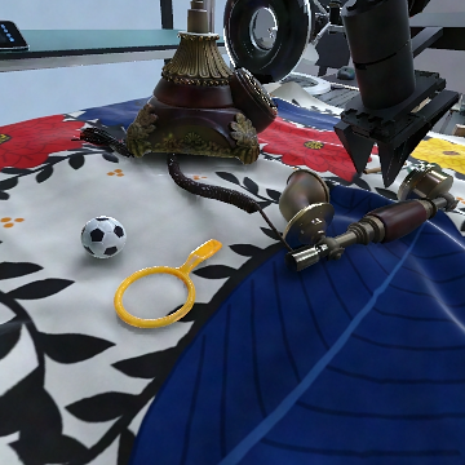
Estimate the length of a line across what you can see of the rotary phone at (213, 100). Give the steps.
Real size ~ 16.3 cm
Edges: (161, 75), (267, 127)
Apparent size = sqrt((267 - 161)**2 + (127 - 75)**2) = 118 px
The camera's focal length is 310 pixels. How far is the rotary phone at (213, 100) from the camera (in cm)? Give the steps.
Depth = focal length * real size / apparent size = 310 * 16.3 / 118 = 42.8 cm
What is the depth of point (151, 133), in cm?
40.7
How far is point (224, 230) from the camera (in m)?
0.31
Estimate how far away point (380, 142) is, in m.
0.34
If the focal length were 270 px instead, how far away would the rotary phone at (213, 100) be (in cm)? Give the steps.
Depth = focal length * real size / apparent size = 270 * 16.3 / 118 = 37.3 cm
